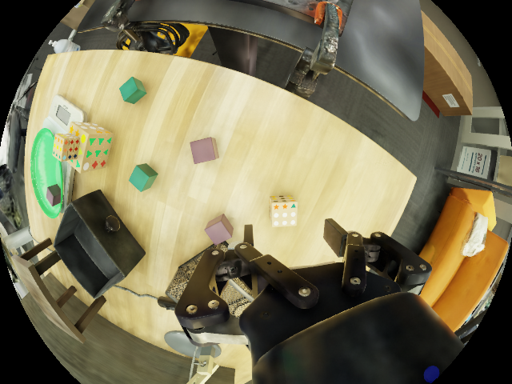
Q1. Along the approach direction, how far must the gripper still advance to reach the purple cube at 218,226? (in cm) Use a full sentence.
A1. Along the gripper's pointing direction, the purple cube at 218,226 lies ahead of the fingertips by 3.8 centimetres.

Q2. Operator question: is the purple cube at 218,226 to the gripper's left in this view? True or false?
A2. True.

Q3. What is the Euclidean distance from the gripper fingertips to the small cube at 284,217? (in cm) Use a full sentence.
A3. The gap between the jaw tips and the small cube at 284,217 is about 3.3 centimetres.

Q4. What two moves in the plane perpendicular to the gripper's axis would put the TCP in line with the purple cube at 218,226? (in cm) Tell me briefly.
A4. It's 7.6 centimetres left and 1.6 centimetres down.

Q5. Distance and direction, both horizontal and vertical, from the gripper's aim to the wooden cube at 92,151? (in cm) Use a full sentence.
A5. Lining up the fingers on the wooden cube at 92,151 means moving them 24.9 centimetres left and 8.7 centimetres up.

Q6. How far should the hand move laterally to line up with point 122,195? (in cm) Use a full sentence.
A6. The side-to-side move that centers the gripper on point 122,195 is 23.4 centimetres left.

